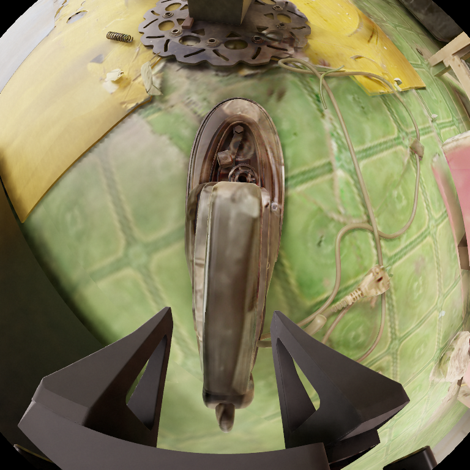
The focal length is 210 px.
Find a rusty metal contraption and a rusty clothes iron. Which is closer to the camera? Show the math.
Rusty metal contraption: at (212, 16), depth ≈ 19.0 cm
Rusty clothes iron: at (226, 239), depth ≈ 10.2 cm
Compare the depths: 10.2 < 19.0
Answer: rusty clothes iron
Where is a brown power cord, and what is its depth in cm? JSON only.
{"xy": [377, 283], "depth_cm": 20.3}
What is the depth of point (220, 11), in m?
0.180
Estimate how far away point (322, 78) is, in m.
0.198
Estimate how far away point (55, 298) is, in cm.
16.3
